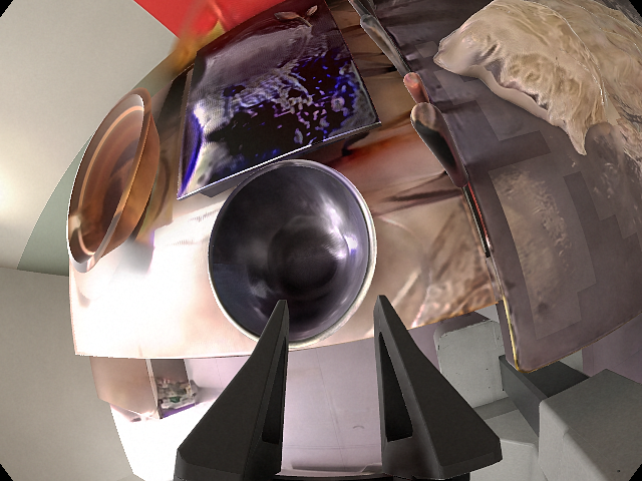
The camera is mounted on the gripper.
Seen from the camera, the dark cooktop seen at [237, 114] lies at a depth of 34.3 centimeters.
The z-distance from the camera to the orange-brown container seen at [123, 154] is 50.9 centimeters.
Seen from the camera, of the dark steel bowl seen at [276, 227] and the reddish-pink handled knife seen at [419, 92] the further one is the dark steel bowl.
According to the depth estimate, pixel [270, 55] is 34.6 centimeters from the camera.
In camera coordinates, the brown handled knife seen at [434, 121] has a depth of 18.8 centimeters.
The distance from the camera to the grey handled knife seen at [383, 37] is 25.0 centimeters.
